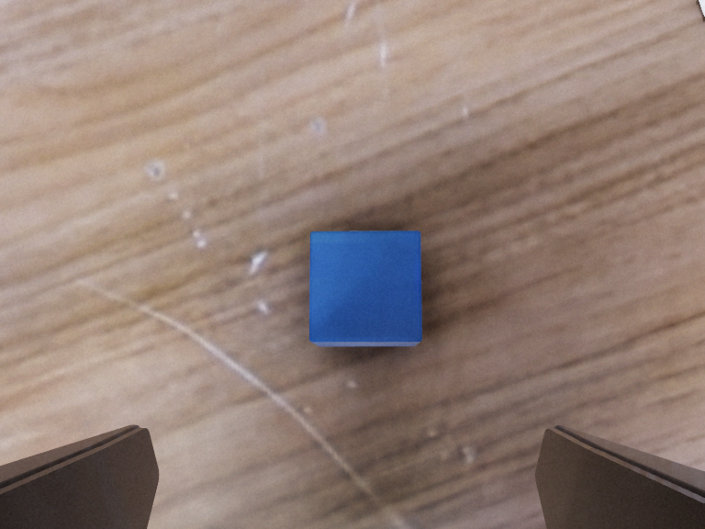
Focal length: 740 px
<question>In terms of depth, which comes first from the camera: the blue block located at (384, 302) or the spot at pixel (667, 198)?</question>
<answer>the blue block located at (384, 302)</answer>
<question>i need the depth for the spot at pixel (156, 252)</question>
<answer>19.9 cm</answer>
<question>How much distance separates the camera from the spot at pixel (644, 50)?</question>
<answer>20.4 cm</answer>
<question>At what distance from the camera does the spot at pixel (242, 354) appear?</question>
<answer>19.4 cm</answer>
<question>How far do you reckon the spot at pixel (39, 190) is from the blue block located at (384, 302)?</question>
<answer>10.2 cm</answer>
